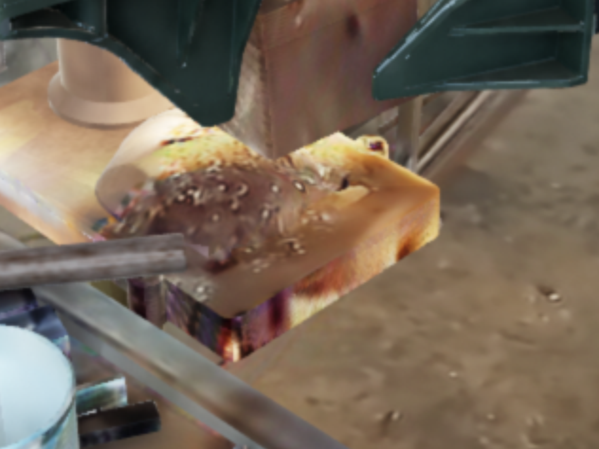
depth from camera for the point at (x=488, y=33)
659 millimeters.

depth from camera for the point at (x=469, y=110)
2566 millimeters.

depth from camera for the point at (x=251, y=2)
566 millimeters.

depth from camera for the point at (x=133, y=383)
755 millimeters.

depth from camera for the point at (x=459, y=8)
654 millimeters.

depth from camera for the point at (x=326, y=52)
640 millimeters.

